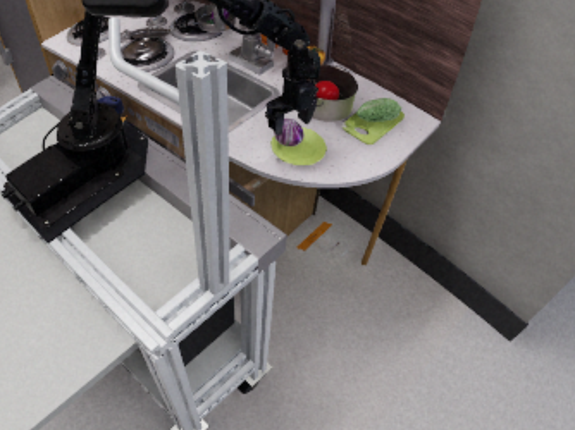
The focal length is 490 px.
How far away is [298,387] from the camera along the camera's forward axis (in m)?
1.12

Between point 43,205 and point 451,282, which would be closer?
point 43,205

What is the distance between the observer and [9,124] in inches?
34.95

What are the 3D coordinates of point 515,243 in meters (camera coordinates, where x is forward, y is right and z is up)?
(1.079, 0.542, -0.050)

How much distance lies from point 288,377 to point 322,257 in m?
0.37

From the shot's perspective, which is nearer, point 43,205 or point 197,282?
point 197,282

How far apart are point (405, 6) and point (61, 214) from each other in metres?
0.70

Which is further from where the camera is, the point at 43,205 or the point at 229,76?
the point at 229,76

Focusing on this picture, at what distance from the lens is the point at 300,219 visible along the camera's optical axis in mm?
1396

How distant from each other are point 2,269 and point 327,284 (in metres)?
0.85

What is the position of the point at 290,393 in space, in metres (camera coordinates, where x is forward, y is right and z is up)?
(1.112, 0.014, -0.420)

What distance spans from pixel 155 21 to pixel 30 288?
739 millimetres

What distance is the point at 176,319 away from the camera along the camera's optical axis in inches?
23.57

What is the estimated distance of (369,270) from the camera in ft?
4.42

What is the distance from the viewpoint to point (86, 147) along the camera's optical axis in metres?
0.70

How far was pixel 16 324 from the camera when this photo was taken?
0.61 m

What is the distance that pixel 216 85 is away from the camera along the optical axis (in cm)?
39.4
